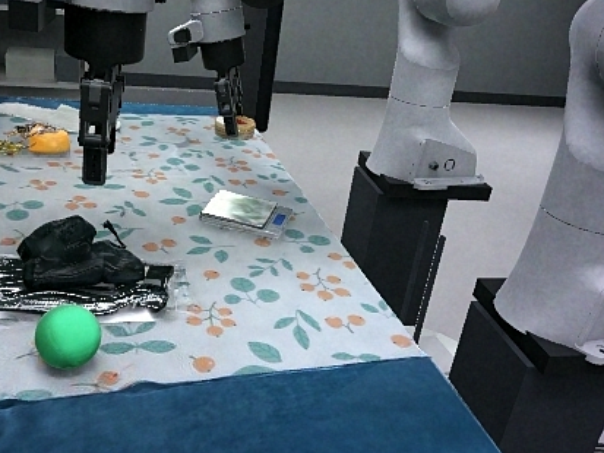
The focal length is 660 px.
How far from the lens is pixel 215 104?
7.861 feet

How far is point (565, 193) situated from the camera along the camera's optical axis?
738mm

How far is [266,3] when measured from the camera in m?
1.003

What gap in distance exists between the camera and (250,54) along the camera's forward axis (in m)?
2.271

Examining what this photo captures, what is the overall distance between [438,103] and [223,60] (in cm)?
38.0

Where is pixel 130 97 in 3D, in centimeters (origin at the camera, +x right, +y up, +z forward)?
(-61.4, 46.5, 232.7)

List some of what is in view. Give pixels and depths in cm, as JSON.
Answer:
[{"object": "silver digital scale", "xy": [249, 215], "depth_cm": 98.1}, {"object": "green ball", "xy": [57, 345], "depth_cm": 59.9}, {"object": "orange tape measure", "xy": [51, 141], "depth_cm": 111.1}]

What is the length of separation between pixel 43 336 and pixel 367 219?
2.451 feet

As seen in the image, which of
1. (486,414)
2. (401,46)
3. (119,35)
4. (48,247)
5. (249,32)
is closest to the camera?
(119,35)

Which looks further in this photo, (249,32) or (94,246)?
(249,32)

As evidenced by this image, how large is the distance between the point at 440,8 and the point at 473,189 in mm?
340

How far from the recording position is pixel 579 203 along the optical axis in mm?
726

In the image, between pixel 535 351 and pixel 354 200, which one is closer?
pixel 535 351

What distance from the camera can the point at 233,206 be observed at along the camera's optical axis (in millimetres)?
1002

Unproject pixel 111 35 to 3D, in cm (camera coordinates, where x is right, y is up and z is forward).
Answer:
(-17.0, 17.1, 58.0)

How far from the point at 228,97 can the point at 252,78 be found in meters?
1.196

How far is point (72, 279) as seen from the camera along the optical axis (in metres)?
0.703

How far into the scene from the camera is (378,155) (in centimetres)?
122.6
